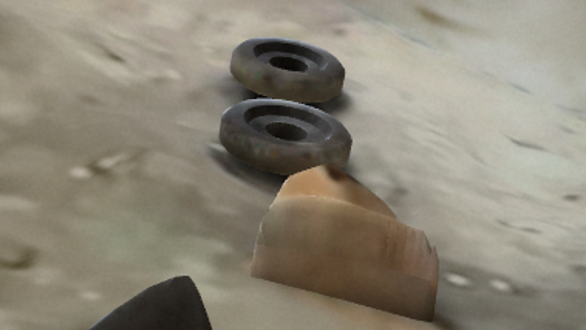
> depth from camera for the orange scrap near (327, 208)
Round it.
around 38 centimeters
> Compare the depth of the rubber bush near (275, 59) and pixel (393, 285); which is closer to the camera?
pixel (393, 285)
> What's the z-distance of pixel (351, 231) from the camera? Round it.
around 38 centimeters
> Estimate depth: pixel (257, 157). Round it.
around 43 centimeters
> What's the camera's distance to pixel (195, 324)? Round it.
around 30 centimeters
